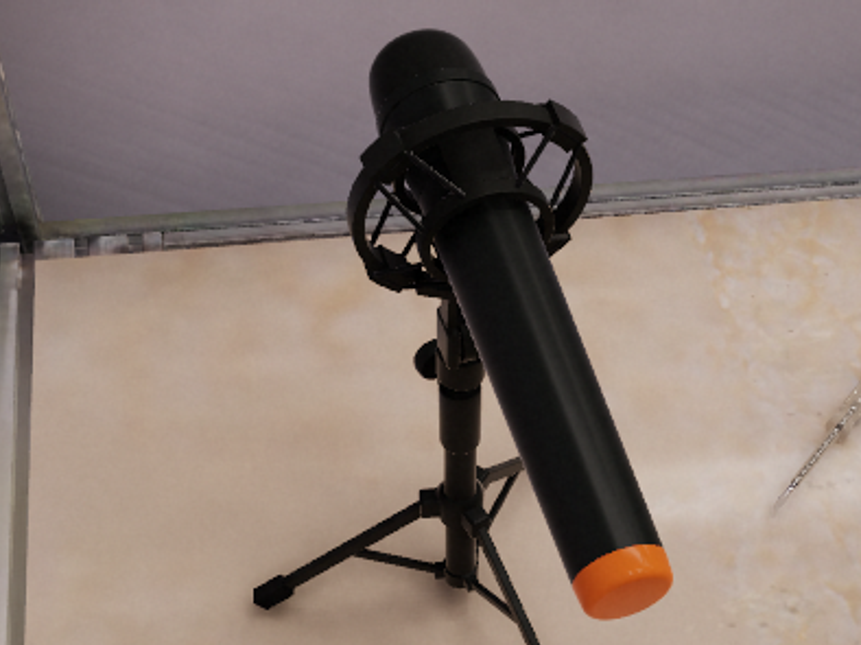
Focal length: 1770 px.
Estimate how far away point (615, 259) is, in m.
1.03
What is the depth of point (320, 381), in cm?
95.1
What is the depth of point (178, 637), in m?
0.84
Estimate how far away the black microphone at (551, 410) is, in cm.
61.4
